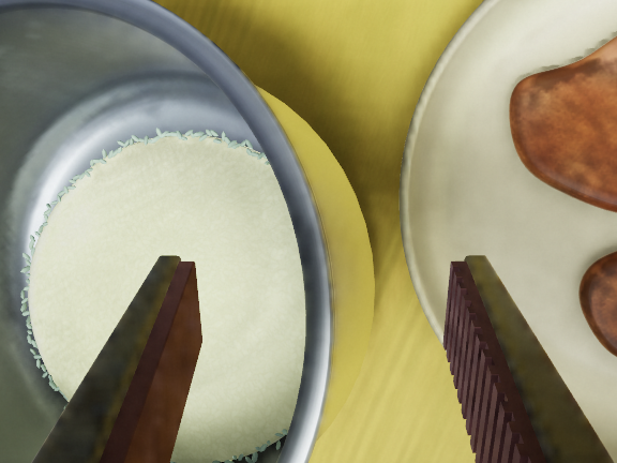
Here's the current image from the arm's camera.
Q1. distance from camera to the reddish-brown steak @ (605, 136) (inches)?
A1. about 10.0 in

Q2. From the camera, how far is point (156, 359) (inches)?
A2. about 4.0 in

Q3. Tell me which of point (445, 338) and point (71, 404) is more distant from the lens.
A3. point (445, 338)

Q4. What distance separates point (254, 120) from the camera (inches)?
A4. about 7.4 in

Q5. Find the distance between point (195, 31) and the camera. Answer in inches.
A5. about 7.6 in

